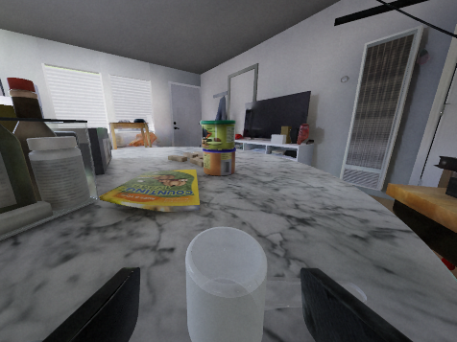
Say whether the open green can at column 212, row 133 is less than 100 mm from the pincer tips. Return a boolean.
false

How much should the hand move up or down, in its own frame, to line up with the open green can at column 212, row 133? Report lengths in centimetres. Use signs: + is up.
16

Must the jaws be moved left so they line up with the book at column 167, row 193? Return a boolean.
true

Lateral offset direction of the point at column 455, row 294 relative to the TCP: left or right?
right

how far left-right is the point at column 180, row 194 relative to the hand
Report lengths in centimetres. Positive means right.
-5

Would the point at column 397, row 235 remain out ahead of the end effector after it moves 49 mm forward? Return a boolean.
true

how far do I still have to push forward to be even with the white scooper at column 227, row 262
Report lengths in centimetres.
1

